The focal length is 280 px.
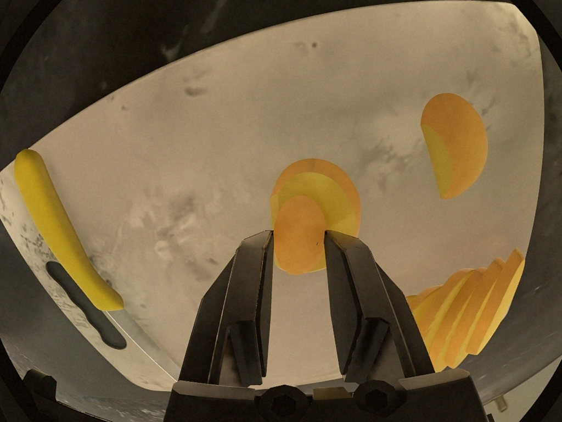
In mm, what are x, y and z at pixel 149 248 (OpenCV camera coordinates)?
(-62, 18, 123)

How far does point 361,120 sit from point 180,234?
0.288 ft

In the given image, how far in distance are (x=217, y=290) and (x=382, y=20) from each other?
0.10 meters

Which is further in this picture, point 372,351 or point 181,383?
point 372,351

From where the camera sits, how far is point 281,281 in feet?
0.43

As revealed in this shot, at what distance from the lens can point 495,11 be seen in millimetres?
70

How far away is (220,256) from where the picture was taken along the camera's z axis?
124 mm

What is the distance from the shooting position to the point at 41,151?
0.10m

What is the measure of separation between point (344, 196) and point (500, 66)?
0.09 metres

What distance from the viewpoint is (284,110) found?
9.4 centimetres

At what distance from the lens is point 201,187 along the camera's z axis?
0.11 meters

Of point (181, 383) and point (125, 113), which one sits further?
point (125, 113)

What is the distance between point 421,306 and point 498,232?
5.8 centimetres

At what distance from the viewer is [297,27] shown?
3.17 inches

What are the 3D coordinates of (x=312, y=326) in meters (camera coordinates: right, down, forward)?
(0.017, 0.063, 0.145)

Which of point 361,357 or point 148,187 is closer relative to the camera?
point 361,357

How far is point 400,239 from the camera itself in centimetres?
11.9

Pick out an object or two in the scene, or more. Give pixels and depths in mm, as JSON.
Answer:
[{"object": "potato slice", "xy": [455, 353], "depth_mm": 114}, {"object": "yellow handled knife", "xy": [32, 172], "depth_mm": 91}]
